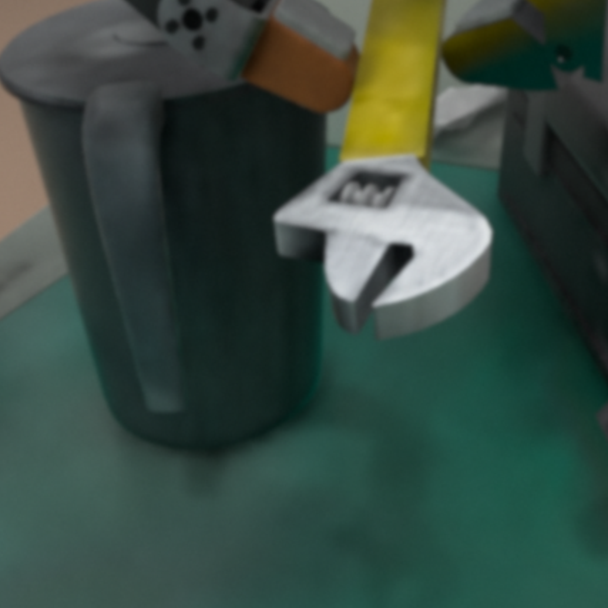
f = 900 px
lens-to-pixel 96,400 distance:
48.0 centimetres.
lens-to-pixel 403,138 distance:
24.2 centimetres.
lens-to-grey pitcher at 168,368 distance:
34.0 centimetres.
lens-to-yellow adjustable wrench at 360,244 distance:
20.8 centimetres.
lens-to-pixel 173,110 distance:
33.2 centimetres.
